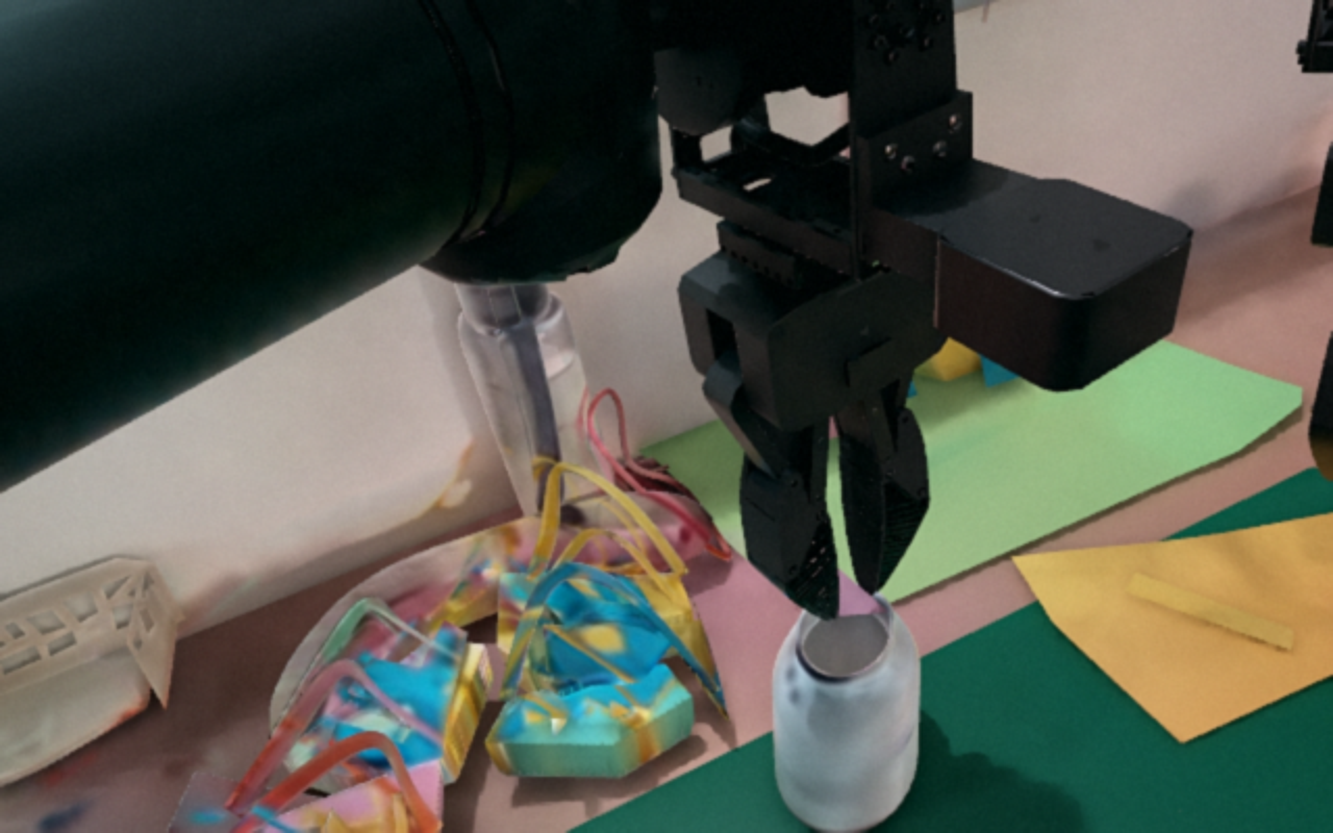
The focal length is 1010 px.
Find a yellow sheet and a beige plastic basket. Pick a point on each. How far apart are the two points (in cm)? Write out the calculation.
Yellow sheet: at (1077, 594), depth ≈ 56.9 cm
Beige plastic basket: at (115, 661), depth ≈ 64.5 cm
Gap across the image ≈ 58.5 cm
Depth gap = 64.5 − 56.9 = 7.6 cm
Total distance = √(gap across the image² + depth gap²) = √(58.5² + 7.6²) = 59.0 cm
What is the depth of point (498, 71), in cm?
21.3
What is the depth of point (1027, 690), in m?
0.527
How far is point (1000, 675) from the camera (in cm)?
53.8
